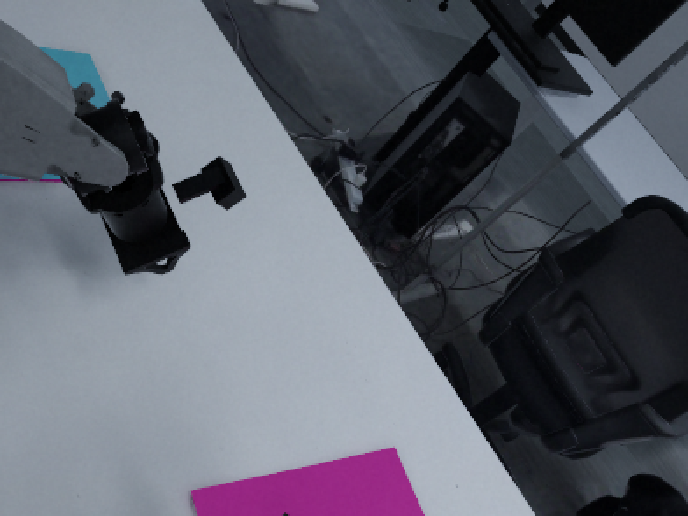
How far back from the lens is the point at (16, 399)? 649 millimetres
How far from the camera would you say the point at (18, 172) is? 542 millimetres
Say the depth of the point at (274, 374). 870 millimetres
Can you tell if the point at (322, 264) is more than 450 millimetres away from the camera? yes
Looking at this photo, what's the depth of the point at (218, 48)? 1261 millimetres
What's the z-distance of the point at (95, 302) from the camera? 772 millimetres
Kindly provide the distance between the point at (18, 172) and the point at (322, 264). 569 millimetres
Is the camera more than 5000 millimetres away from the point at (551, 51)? no
